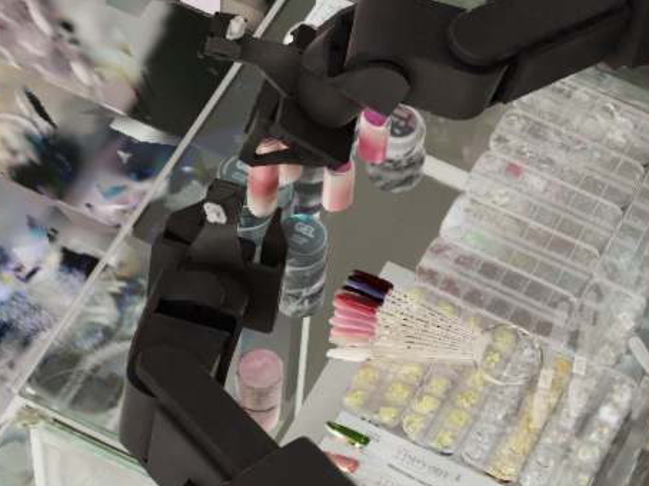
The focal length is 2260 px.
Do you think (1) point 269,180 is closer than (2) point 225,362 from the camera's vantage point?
No

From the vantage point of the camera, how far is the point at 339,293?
1.791 meters

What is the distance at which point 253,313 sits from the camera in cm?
173.3

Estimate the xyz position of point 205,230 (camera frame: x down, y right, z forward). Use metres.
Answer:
(-0.009, -0.089, 1.684)

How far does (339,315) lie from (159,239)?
0.544ft

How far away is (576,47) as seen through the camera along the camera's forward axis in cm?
166.2

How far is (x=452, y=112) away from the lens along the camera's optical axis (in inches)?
64.80

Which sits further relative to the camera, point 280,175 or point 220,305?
point 280,175

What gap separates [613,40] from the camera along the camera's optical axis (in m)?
1.694

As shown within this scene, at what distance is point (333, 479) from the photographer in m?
1.478

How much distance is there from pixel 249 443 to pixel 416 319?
28.2 cm

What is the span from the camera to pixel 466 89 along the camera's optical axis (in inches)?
63.85

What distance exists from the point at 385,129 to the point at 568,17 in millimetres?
245

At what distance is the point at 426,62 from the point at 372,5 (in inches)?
2.47

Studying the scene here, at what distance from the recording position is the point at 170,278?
1688 mm

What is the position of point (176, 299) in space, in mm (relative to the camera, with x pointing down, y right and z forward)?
(42, -110, 1673)

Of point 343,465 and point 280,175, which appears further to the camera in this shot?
point 280,175
